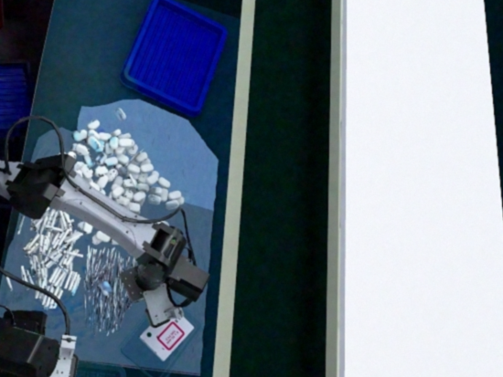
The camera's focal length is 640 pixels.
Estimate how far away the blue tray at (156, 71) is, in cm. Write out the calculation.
True size ≈ 21.8 cm
Opposite edges: (135, 38), (214, 72)
Size in the image = √((214 − 135)² + (72 − 38)²) = 86 px
Distance from the camera = focal length × true size ÷ size in the image = 640 × 21.8 ÷ 86 = 162.2 cm
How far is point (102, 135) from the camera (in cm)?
147.0
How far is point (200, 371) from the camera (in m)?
1.407
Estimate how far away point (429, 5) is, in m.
1.378
